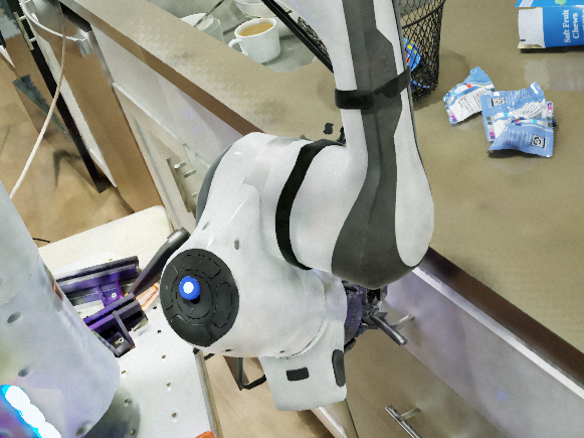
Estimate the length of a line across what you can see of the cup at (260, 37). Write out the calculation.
True size ~ 9.8 cm
Opposite edges: (240, 26), (280, 48)
Size in pixels = sqrt((280 - 240)**2 + (48 - 26)**2) = 46 px
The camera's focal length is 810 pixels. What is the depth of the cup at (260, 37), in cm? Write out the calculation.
Depth = focal length * true size / size in pixels = 810 * 9.8 / 46 = 172.6 cm
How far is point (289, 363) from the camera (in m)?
0.69
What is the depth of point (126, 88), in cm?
176.1
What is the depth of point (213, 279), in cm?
57.0
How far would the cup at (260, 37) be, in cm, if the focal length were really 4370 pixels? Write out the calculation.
Depth = focal length * true size / size in pixels = 4370 * 9.8 / 46 = 931.0 cm
